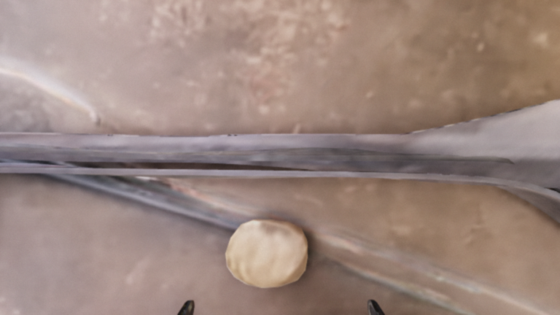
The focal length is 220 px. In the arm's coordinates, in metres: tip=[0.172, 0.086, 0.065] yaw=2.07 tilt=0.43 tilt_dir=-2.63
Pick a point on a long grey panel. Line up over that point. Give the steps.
Long grey panel: at (512, 166)
Where the gripper would land: (281, 256)
Error right in the picture ≈ 0.122 m
Error up in the picture ≈ 0.059 m
Picture right, in the arm's axes = (cos(yaw), sin(yaw)) = (cos(2.07), sin(2.07)) = (-0.479, 0.878)
Picture up, in the arm's axes = (-sin(yaw), cos(yaw)) = (-0.878, -0.479)
Move = error right × picture right + error up × picture up = 0.122 × (-0.479, 0.878) + 0.059 × (-0.878, -0.479) = (-0.110, 0.079) m
Target = tip + move = (0.172, 0.086) + (-0.110, 0.079) = (0.062, 0.165) m
Distance to move = √((-0.110)² + 0.079²) = 0.135 m
Lined up before the move (within 0.02 m)? 0.135 ≥ 0.02, so no
